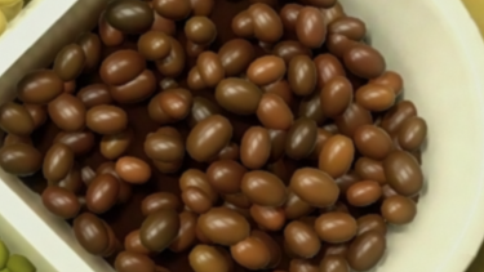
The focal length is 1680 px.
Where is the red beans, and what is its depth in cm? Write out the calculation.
Location: (218, 147)
Endpoints: (144, 142), (283, 147)
Apparent span = √((283 - 144)² + (147 - 142)²) = 139 px
Physical span ≈ 2.5 cm
Depth = focal length × physical span / apparent span = 1680 × 2.5 / 139 = 30.2 cm
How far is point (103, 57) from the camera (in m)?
0.30
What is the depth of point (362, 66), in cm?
29.9
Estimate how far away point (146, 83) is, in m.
0.30
